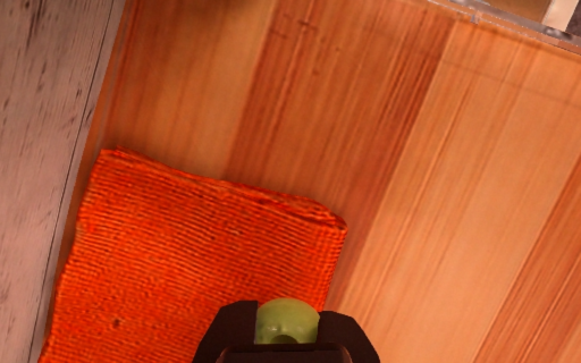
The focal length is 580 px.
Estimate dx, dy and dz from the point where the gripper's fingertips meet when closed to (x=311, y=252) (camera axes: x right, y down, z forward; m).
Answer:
(0.009, -0.026, 0.020)

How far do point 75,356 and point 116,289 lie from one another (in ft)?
0.112

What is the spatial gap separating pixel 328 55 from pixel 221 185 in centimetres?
6.2

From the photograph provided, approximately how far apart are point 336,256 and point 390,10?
0.090 m

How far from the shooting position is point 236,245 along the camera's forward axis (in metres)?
0.216

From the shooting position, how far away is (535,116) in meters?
0.205

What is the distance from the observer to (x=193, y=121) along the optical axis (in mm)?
215

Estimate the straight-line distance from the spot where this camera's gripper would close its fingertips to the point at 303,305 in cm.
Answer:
1.7

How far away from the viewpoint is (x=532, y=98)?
0.204 metres

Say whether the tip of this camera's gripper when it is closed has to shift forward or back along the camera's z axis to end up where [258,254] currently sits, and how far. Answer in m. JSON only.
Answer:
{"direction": "forward", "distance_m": 0.022}

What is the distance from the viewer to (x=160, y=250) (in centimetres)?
22.0

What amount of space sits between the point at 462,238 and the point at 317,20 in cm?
9.8

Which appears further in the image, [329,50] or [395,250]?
[395,250]

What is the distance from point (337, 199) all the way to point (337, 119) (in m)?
0.031

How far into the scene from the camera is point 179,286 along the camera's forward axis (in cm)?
22.4

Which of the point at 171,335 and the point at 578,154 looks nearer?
the point at 578,154

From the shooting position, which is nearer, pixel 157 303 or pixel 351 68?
pixel 351 68

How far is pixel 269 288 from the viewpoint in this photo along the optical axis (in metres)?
0.220

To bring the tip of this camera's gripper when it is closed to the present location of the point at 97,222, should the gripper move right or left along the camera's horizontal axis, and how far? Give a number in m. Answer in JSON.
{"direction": "left", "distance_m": 0.070}

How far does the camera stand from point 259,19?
7.98 inches

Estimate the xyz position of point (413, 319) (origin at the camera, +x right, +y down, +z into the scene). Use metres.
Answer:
(0.049, 0.055, 0.232)

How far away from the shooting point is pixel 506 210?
21.6 centimetres

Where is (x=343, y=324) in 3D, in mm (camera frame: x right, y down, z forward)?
(16, 44, 179)

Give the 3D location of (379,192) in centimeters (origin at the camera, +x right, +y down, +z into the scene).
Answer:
(3.4, 0.4, 21.8)

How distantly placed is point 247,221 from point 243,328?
0.162 feet
